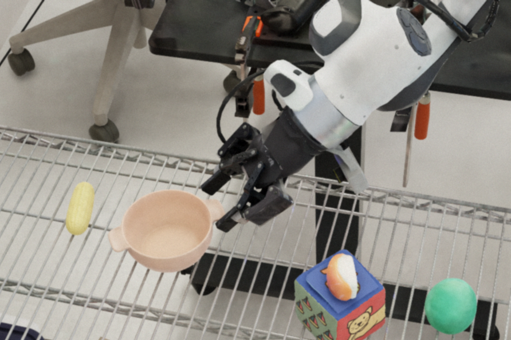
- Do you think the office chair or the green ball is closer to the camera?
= green ball
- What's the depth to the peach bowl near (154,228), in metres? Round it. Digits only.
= 1.4
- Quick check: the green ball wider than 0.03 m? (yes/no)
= yes
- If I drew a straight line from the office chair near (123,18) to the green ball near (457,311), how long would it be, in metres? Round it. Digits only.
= 1.6
